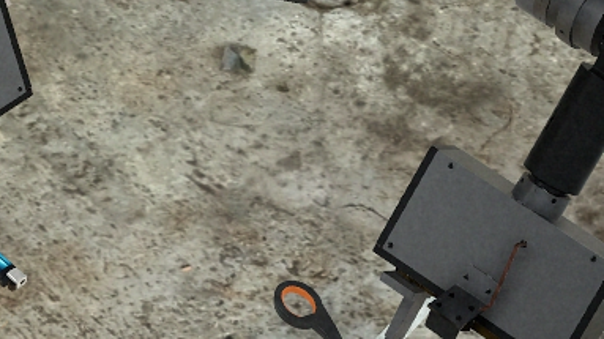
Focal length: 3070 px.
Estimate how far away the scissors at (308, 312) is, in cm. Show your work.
Physical size ≈ 3.1 cm
Edge pixels: (287, 324), (323, 304)
Size in pixels = √((323 - 287)² + (324 - 304)²) = 41 px
Distance = focal length · physical size / size in pixels = 3070 · 3.1 / 41 = 232.1 cm
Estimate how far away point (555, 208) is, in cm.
200.4
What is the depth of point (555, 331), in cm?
198.8
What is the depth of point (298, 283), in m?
2.25
